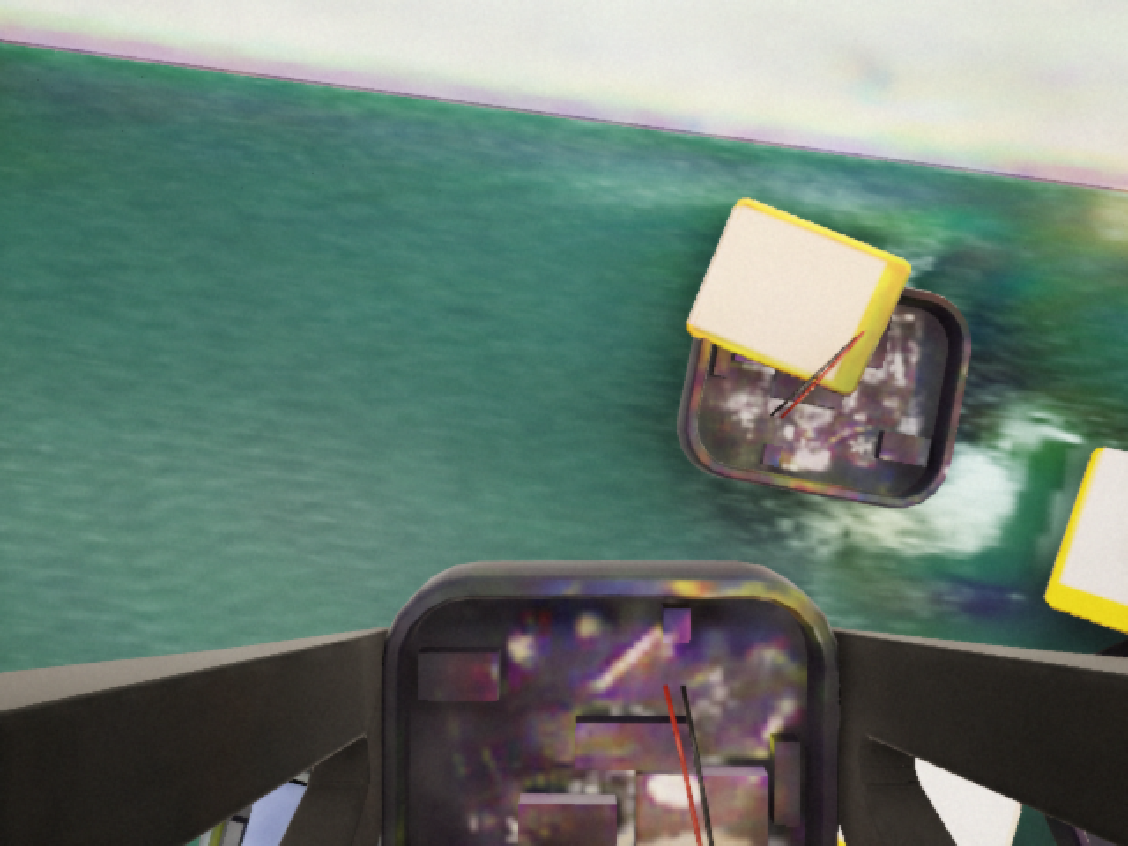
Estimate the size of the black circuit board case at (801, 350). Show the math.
Actual size ≈ 5.3 cm
Edges: (687, 329), (965, 382)
Apparent size = sqrt((965 - 687)^2 + (382 - 329)^2) = 283 px
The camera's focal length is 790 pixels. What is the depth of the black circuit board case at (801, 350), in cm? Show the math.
Depth = focal length * actual size / apparent size = 790 * 5.3 / 283 = 14.8 cm
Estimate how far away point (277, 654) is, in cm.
5.8
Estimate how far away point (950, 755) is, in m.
0.063
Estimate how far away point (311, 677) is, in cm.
6.4
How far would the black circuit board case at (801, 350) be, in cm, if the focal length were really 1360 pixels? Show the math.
Depth = focal length * actual size / apparent size = 1360 * 5.3 / 283 = 25.5 cm
